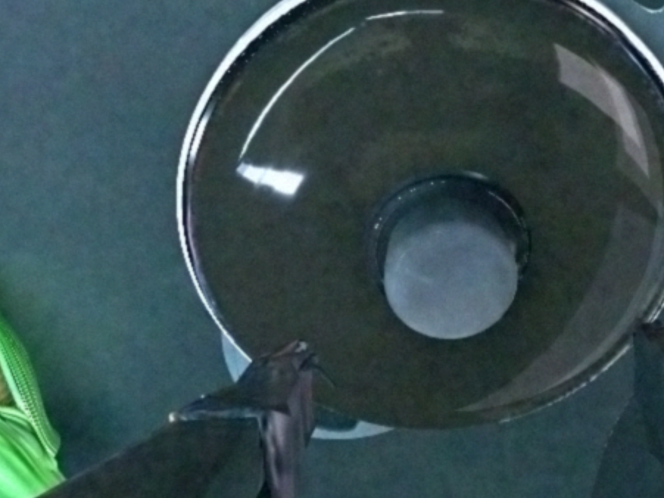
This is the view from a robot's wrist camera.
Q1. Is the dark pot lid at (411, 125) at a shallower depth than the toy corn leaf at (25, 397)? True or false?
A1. true

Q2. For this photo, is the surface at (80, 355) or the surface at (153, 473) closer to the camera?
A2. surface at (153, 473)

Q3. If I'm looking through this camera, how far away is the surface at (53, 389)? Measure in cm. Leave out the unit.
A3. 29.8

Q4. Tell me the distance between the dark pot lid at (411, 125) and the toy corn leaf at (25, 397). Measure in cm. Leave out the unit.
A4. 15.5

